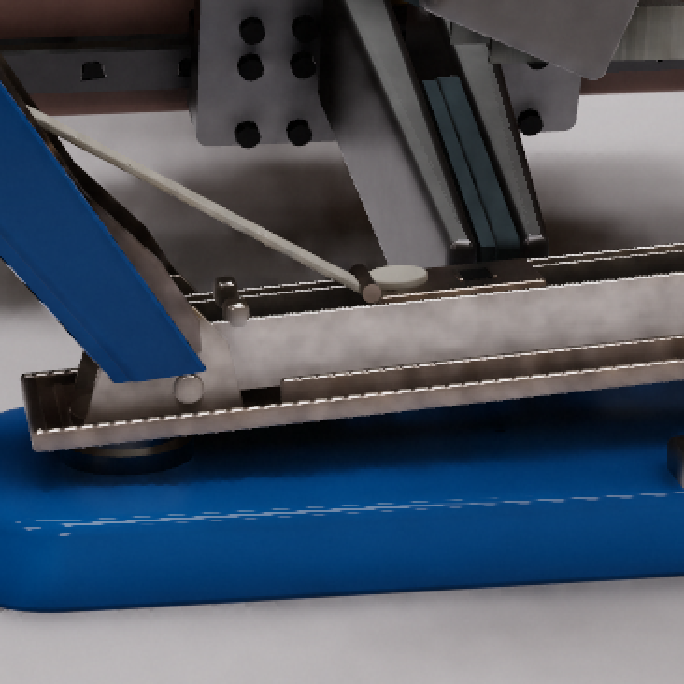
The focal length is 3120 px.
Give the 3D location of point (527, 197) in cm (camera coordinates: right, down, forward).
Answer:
(2.5, -1.9, 41.7)

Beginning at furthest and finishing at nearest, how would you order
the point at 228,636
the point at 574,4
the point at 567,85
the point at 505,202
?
1. the point at 567,85
2. the point at 505,202
3. the point at 228,636
4. the point at 574,4

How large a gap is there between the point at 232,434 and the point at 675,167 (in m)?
0.207

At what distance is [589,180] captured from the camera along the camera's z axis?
22.74 inches

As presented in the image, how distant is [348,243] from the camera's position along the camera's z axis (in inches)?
21.04

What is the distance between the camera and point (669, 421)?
1.324 ft

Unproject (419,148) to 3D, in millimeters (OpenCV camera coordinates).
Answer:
(11, -26, 425)

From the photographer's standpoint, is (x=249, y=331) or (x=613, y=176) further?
(x=613, y=176)

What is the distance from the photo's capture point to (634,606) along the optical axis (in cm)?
37.0

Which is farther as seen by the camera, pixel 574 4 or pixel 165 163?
pixel 165 163

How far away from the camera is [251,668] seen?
35.3 centimetres

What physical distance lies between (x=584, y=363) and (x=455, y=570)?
3.4cm

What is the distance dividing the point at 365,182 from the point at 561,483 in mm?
84

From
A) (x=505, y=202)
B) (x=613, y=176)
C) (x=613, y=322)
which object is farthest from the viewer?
(x=613, y=176)

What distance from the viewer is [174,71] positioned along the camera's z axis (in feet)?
1.579

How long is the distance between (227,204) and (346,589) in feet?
0.649

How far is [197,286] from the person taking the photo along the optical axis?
50.9 cm

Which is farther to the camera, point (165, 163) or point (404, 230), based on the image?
point (165, 163)

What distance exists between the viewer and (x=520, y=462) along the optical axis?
15.28 inches

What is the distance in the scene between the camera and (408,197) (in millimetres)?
426

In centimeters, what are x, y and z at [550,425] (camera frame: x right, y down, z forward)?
(2.7, 1.1, 40.2)

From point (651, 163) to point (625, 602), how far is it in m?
0.230

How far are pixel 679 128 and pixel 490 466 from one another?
0.803 ft
